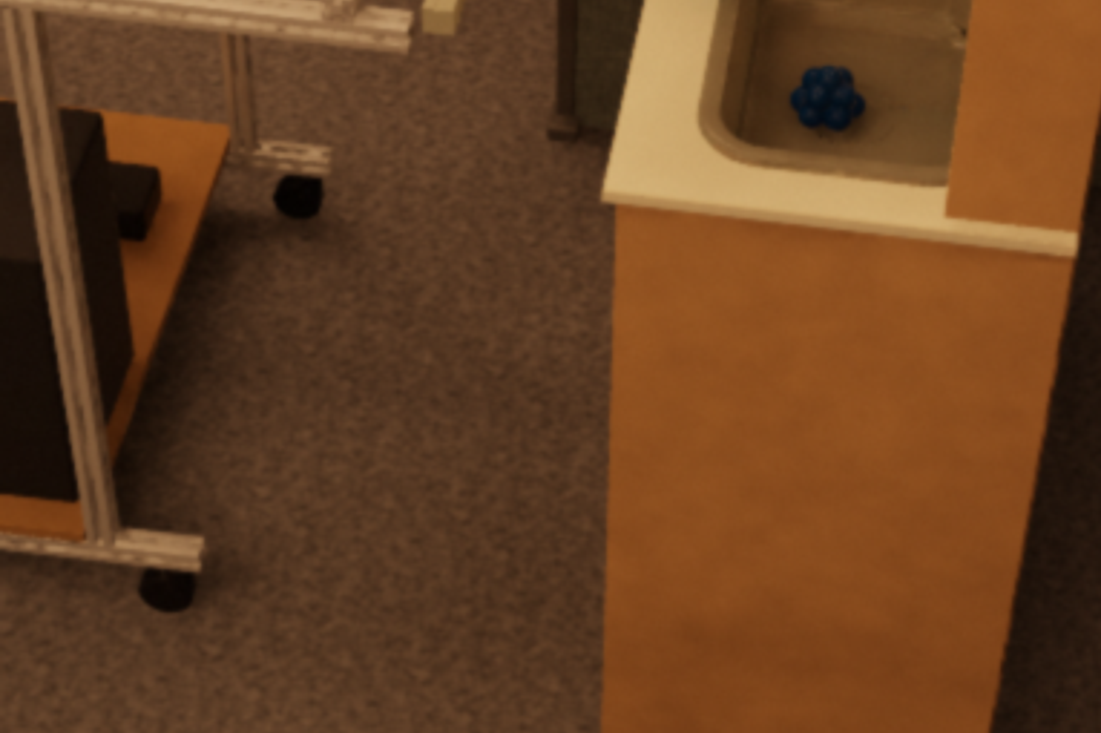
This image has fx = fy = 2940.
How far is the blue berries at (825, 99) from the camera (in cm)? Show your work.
Physical span ≈ 4.7 cm
Edges: (791, 99), (865, 99)
Apparent span = 865 - 791 = 74 px
Depth = focal length * physical span / apparent span = 2940 * 4.7 / 74 = 186.7 cm
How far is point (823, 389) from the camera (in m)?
1.84
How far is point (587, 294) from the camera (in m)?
2.55
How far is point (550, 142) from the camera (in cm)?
268.6
